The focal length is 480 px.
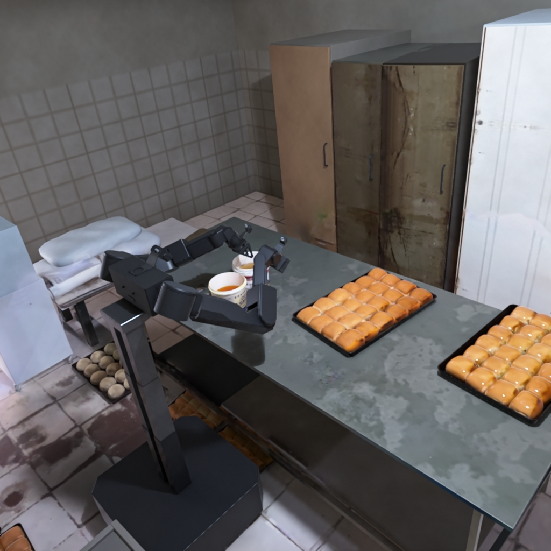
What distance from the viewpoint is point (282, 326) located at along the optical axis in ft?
7.23

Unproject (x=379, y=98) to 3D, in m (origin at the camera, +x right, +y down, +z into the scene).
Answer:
(0.613, -1.043, 2.842)

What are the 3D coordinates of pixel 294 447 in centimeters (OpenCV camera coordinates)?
(9.0, 83.7, 234.5)

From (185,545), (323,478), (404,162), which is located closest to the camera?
(185,545)

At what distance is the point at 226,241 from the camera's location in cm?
223.3

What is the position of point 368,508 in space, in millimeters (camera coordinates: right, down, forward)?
(395, 984, 2042)

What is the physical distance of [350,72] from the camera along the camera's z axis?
291.8 cm

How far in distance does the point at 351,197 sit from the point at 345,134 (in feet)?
1.42

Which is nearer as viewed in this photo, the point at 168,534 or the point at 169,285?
the point at 169,285

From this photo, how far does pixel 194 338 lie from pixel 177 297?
1.64m

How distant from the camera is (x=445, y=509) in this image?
200.5cm

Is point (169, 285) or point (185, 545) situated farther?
point (185, 545)

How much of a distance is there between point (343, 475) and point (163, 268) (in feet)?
4.08

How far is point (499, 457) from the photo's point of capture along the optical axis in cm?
151.8

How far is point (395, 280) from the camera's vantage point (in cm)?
234.3

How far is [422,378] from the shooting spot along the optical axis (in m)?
1.84

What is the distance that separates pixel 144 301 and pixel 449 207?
6.456 feet

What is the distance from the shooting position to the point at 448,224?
9.604 ft

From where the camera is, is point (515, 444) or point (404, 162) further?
point (404, 162)

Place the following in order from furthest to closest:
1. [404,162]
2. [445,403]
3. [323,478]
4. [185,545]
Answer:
[404,162]
[323,478]
[185,545]
[445,403]

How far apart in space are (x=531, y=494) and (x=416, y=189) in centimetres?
192.9

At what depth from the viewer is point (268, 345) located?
2.10m

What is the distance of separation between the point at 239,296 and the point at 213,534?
1.03 metres
